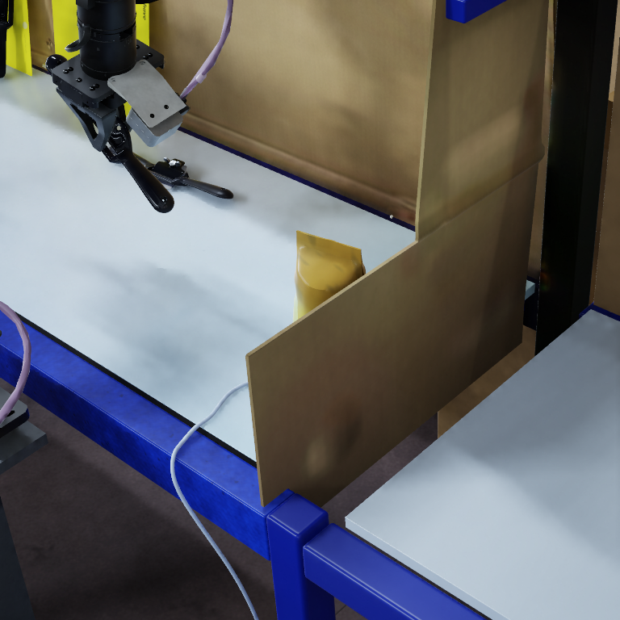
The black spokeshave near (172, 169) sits 152 cm from the camera.
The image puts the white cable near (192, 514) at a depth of 113 cm.
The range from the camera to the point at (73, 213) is 147 cm.
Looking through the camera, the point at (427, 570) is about 100 cm away.
